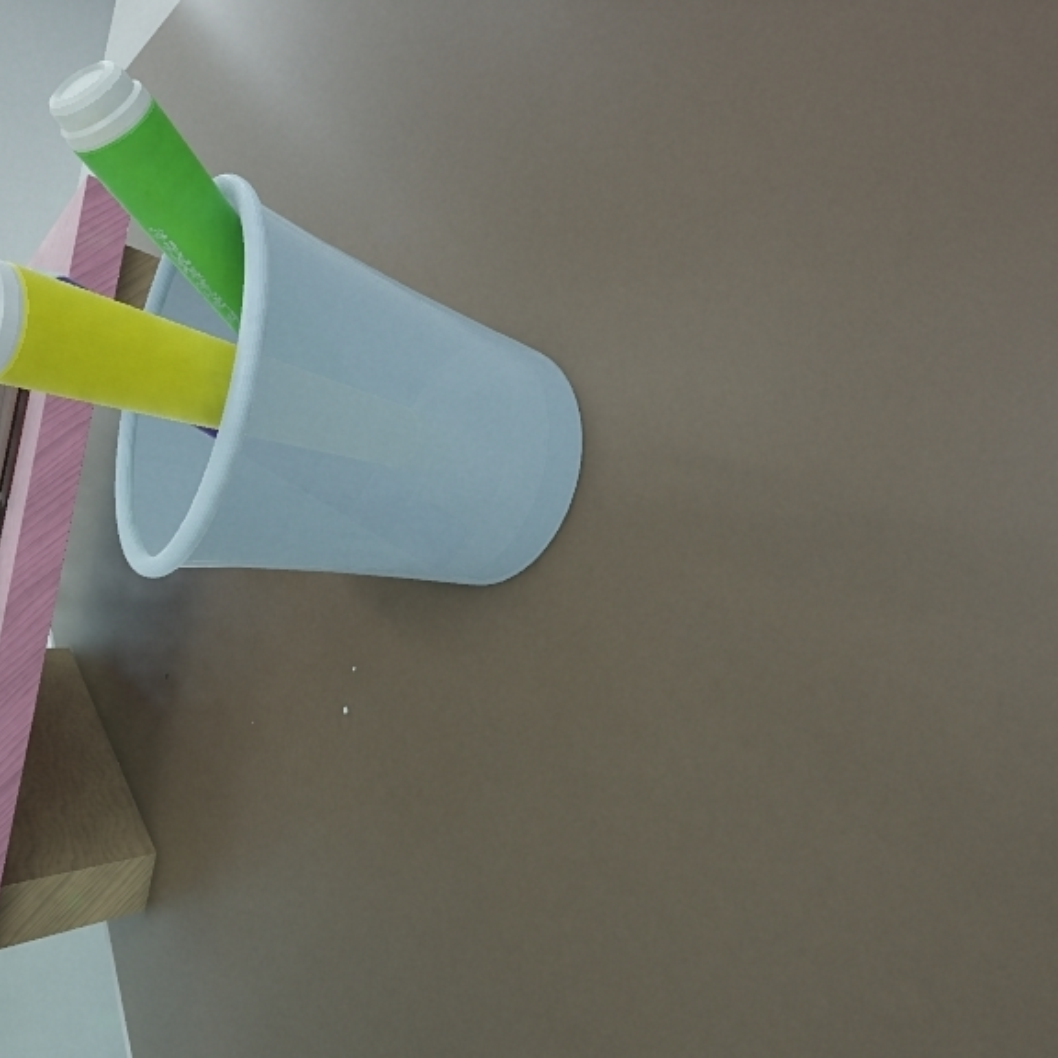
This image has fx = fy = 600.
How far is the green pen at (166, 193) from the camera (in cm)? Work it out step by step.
Real span ≈ 1.6 cm
Edge pixels: (136, 221), (201, 164)
Span in pixels = √((201 − 136)² + (221 − 164)²) = 86 px
Distance from the camera = focal length × real span / span in pixels = 600 × 1.6 / 86 = 11.2 cm
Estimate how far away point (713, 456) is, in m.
0.148
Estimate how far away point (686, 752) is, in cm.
14.3
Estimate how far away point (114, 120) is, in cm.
9.9
